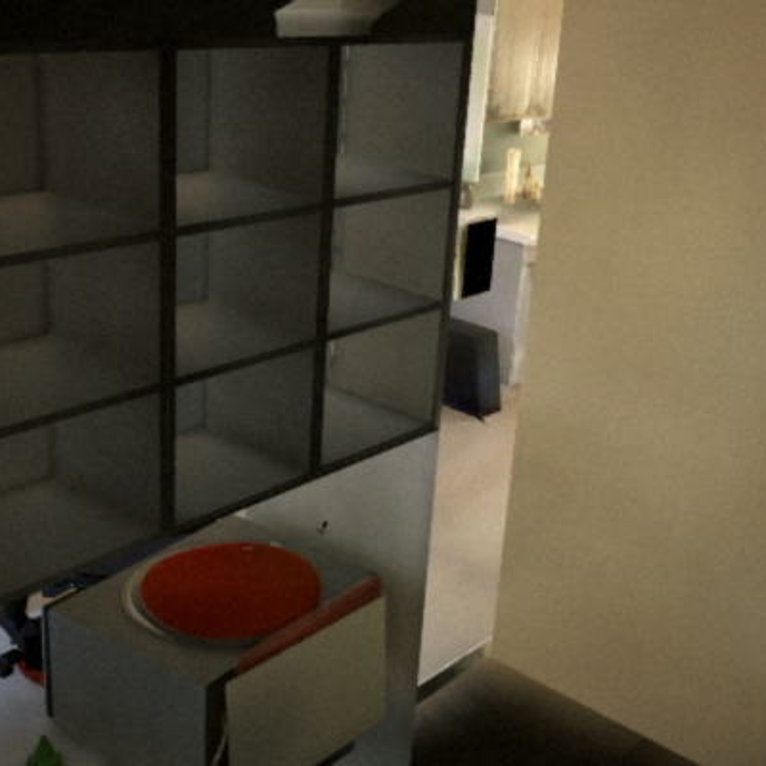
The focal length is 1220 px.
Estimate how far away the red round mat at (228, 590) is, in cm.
252.7
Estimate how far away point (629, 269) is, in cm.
359.2
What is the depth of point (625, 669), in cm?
395.6
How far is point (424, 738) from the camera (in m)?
3.849
